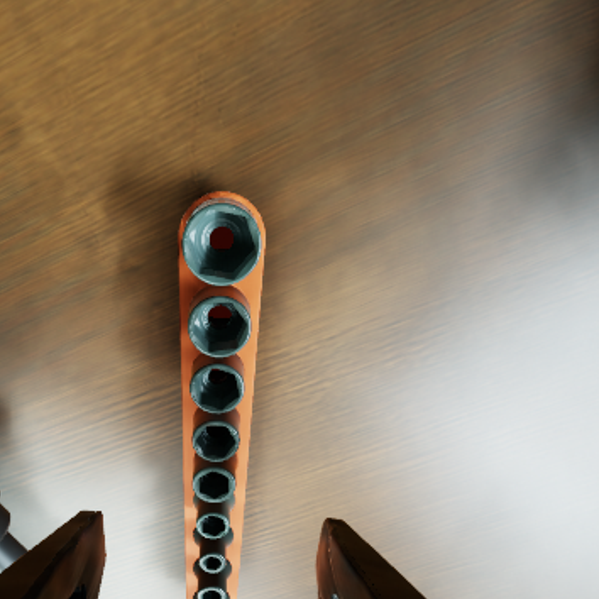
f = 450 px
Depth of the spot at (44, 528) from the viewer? The spot at (44, 528) lies at roughly 11.9 cm from the camera.
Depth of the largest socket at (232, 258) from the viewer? The largest socket at (232, 258) lies at roughly 9.9 cm from the camera.
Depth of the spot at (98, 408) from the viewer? The spot at (98, 408) lies at roughly 11.3 cm from the camera.
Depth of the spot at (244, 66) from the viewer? The spot at (244, 66) lies at roughly 10.3 cm from the camera.
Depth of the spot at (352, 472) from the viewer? The spot at (352, 472) lies at roughly 13.1 cm from the camera.
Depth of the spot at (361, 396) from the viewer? The spot at (361, 396) lies at roughly 12.6 cm from the camera.
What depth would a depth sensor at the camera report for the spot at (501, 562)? The distance between the lens and the spot at (501, 562) is 14.8 cm.
